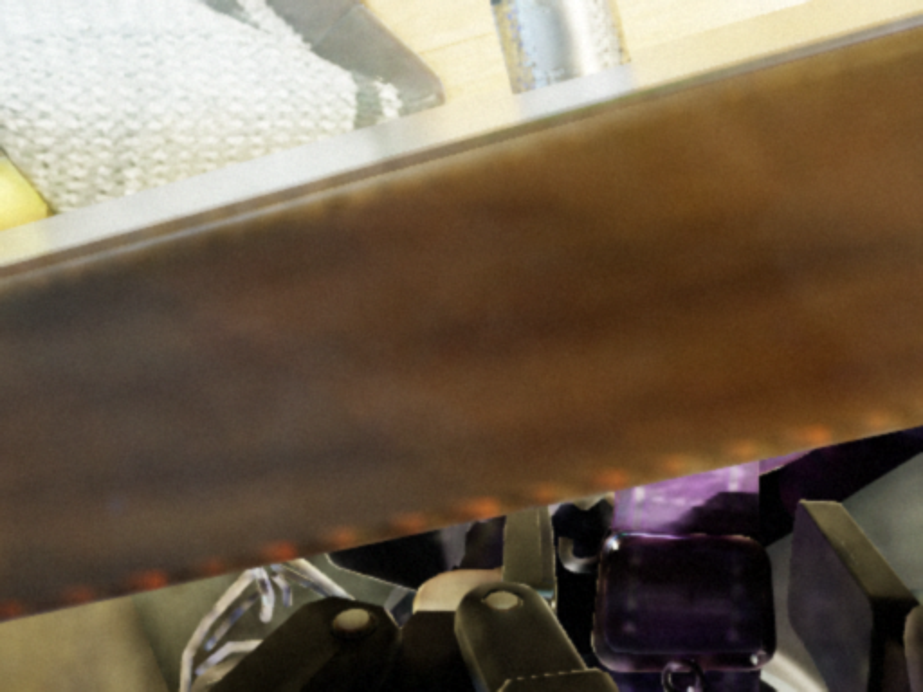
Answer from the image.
The bent metal wires at (246, 575) vs. the point at (575, 637) — which is nearer the gripper? The point at (575, 637).
How far does the hand need to go straight ahead to be even with the point at (779, 664), in millimetres? About 14 mm.
The point at (779, 664): lateral and vertical shift needed to align the TCP, in millimetres? Right: 25 mm; down: 31 mm.
How far apart sideways are the gripper tips and the point at (428, 537), and in what direction, in millimetres? Left: 44 mm.
The point at (428, 537): how far in front of the fingers, along the direction the hand points, in millimetres? About 27 mm.
